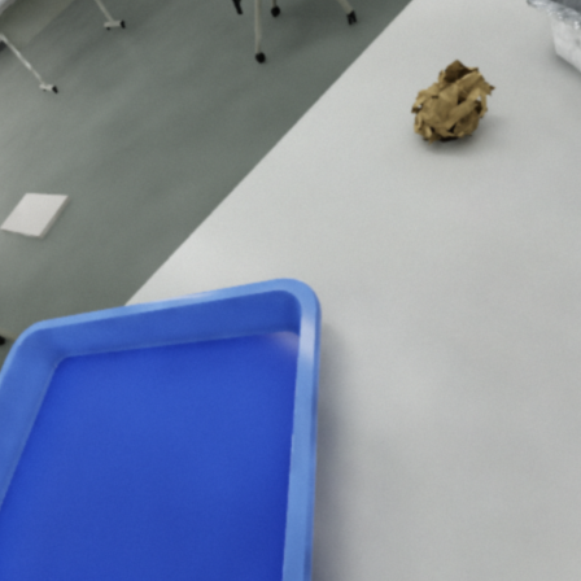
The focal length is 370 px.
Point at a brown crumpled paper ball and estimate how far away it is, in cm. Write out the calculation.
Position in the image: (453, 117)
Edge pixels: (432, 84), (474, 129)
Size in the image = √((474 - 432)² + (129 - 84)²) = 62 px
Real size ≈ 5.7 cm
Distance from the camera = focal length × real size / size in the image = 370 × 5.7 / 62 = 34.0 cm
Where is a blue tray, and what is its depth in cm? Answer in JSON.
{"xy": [138, 494], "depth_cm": 31.2}
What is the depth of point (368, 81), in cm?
46.3
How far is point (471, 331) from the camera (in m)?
0.267
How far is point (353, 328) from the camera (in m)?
0.307
